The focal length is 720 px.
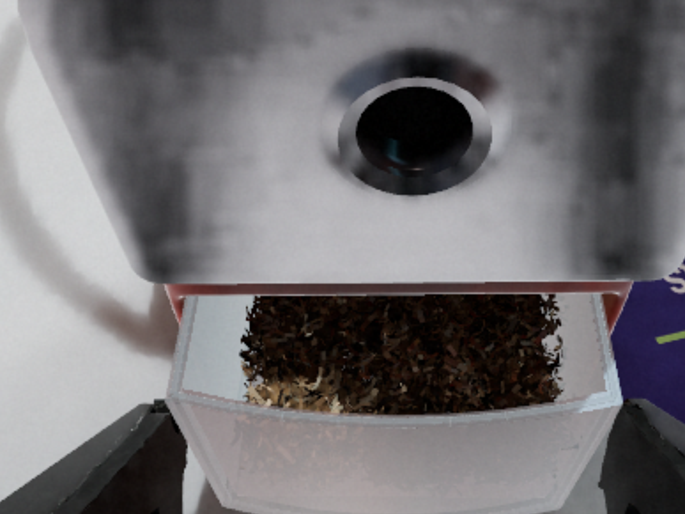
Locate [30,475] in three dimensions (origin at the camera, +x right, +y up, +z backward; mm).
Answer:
(-55, -39, -131)

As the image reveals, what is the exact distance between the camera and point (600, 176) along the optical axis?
0.060m

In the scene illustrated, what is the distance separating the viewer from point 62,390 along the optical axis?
5.57 inches

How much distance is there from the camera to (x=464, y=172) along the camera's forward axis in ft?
0.195

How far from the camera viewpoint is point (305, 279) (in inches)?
2.85

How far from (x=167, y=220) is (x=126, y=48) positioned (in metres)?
0.018

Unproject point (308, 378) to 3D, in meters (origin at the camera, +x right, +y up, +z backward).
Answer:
(-0.005, -0.019, -0.114)

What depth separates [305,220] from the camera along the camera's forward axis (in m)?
0.066

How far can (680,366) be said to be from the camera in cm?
13.8

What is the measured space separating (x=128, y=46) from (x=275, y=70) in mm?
10

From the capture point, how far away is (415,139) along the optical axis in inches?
2.49

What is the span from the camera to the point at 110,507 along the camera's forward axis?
0.239 feet

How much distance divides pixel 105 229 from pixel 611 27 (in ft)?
0.452

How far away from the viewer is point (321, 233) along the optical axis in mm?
67

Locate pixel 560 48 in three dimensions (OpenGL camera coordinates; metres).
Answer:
(0.015, 0.015, -0.051)

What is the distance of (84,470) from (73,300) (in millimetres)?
85
